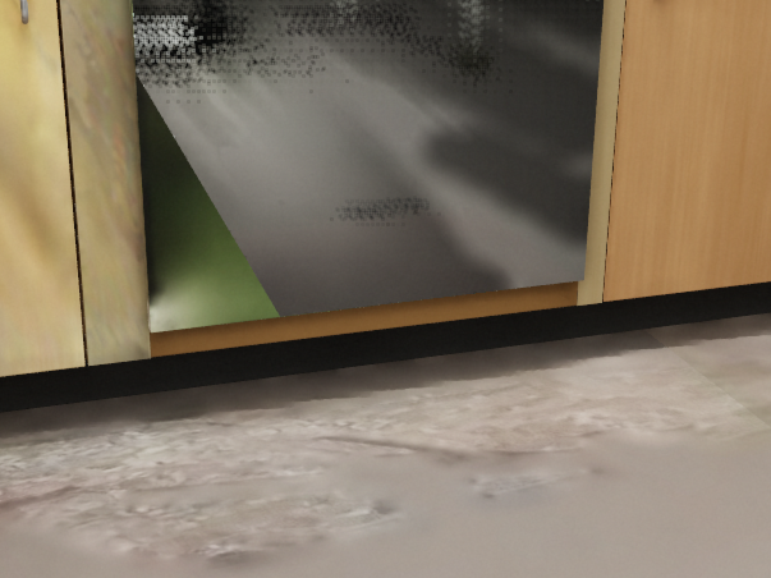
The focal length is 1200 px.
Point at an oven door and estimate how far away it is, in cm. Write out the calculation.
Pixel: (264, 207)
Edge pixels: (138, 142), (595, 123)
Size in the image = √((595 - 138)² + (142 - 123)²) = 457 px
Actual size ≈ 59.9 cm
Depth = focal length × actual size / size in the image = 1200 × 59.9 / 457 = 157.3 cm
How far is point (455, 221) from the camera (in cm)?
156.7
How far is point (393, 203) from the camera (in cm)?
153.5
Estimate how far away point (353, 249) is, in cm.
154.0
